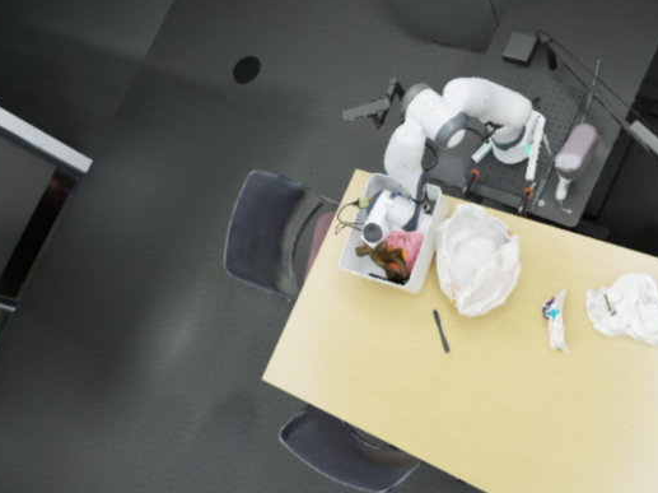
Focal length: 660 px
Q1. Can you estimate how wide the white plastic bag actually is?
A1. about 0.28 meters

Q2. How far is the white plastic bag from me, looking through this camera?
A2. about 2.39 meters

